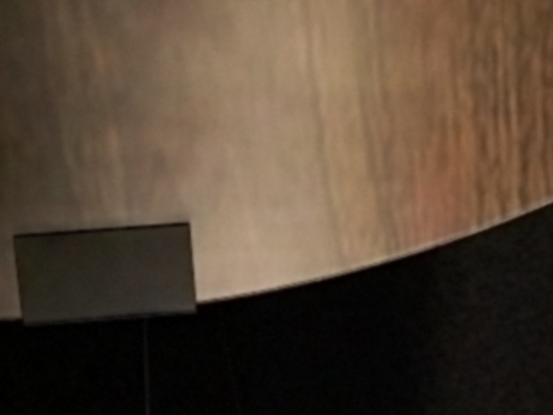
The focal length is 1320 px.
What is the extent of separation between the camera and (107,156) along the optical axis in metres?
0.370

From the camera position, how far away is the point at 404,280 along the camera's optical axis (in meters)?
1.561

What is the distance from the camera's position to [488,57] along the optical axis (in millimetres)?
374

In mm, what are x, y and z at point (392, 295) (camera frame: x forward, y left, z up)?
(1566, -134, -102)

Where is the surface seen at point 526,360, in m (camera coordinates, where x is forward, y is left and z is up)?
(1.610, -0.295, -0.181)

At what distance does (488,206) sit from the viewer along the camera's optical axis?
1.271 feet

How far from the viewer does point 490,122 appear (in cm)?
38.0

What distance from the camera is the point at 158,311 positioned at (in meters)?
0.383

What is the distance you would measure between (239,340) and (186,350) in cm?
27.5

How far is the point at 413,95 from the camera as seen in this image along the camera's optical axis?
375mm

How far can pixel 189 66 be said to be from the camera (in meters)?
0.365

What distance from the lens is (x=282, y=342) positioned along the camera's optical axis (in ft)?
5.147

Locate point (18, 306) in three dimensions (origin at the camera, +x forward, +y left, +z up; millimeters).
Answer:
(381, 74, -28)

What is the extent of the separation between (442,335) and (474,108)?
48.44 inches
